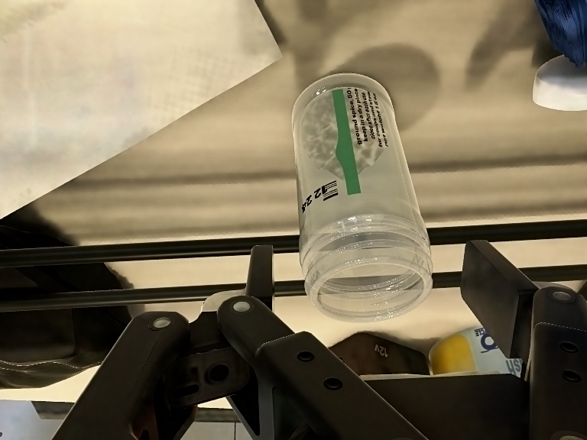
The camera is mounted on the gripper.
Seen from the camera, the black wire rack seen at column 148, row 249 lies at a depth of 233 mm.
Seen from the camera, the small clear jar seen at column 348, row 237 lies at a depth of 158 mm.
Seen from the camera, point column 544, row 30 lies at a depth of 202 mm.
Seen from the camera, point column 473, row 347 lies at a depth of 399 mm.
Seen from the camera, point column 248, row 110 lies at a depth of 228 mm.
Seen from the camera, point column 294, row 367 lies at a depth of 88 mm.
